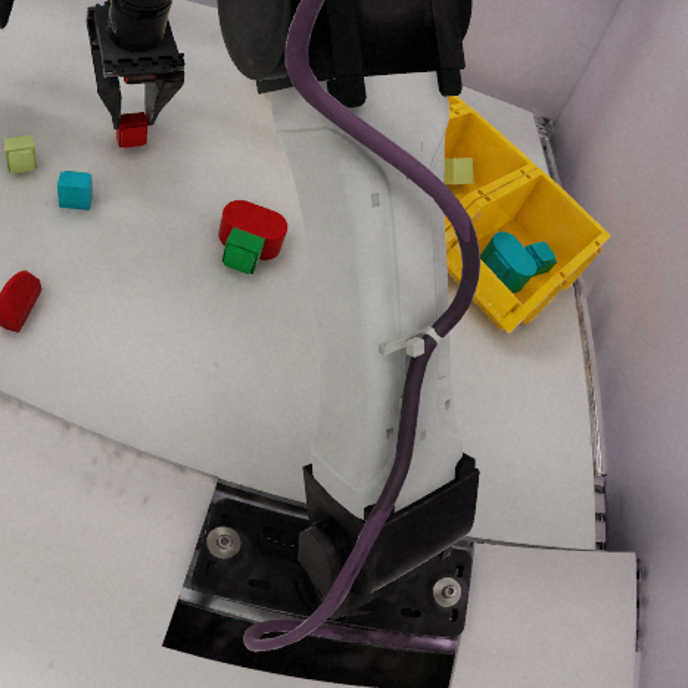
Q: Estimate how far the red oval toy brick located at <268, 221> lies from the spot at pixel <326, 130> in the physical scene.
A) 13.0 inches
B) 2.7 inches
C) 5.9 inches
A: A
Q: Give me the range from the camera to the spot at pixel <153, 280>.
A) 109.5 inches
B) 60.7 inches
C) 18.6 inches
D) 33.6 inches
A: C
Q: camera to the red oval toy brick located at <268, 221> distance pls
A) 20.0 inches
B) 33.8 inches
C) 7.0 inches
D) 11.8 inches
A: A
